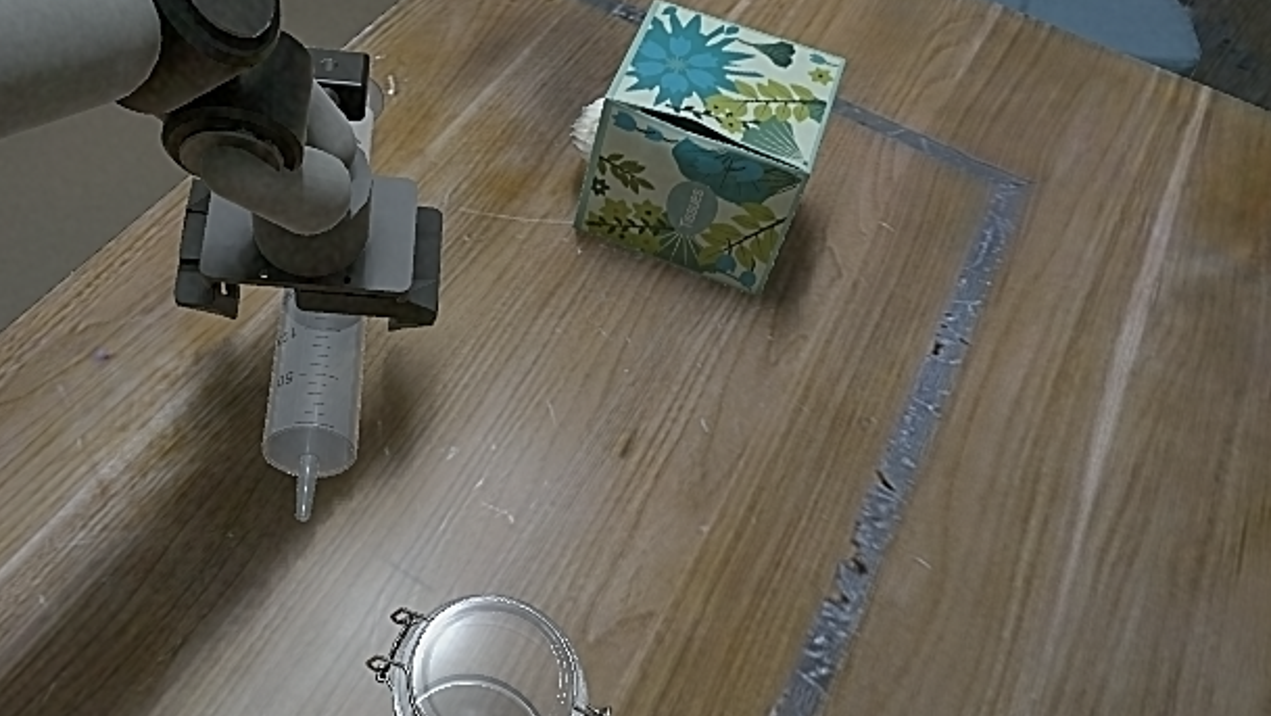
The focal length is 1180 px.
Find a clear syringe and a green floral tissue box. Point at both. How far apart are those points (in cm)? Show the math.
Clear syringe: pixel (320, 362), depth: about 62.1 cm
Green floral tissue box: pixel (664, 155), depth: about 69.8 cm
Difference across the image: about 22.4 cm
Depth difference = 69.8 - 62.1 = 7.7 cm
Distance = sqrt(difference across the image^2 + depth difference^2) = sqrt(22.4^2 + 7.7^2) = 23.7 cm
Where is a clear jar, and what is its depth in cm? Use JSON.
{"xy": [495, 675], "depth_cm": 47.7}
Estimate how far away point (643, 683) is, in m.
0.572
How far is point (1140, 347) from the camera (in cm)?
75.2
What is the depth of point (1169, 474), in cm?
68.7
